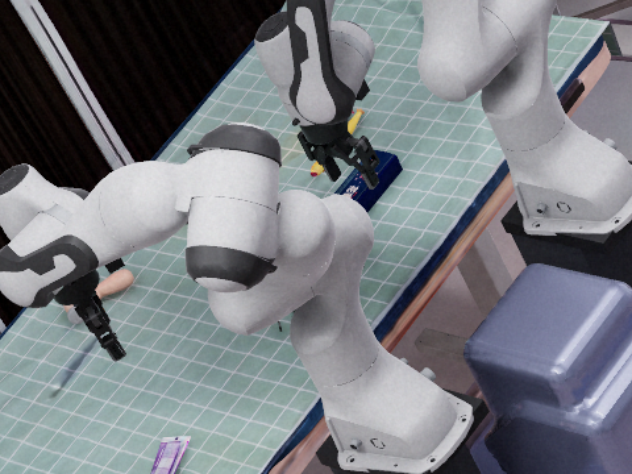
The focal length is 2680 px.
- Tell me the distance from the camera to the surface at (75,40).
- about 4.80 m
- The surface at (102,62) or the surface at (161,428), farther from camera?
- the surface at (102,62)
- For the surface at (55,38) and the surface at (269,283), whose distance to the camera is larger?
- the surface at (55,38)
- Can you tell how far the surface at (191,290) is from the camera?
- about 4.39 m
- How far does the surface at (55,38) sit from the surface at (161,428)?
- about 0.90 m
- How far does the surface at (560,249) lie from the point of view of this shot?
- about 4.16 m
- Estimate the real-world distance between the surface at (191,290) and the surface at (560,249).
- about 0.63 m
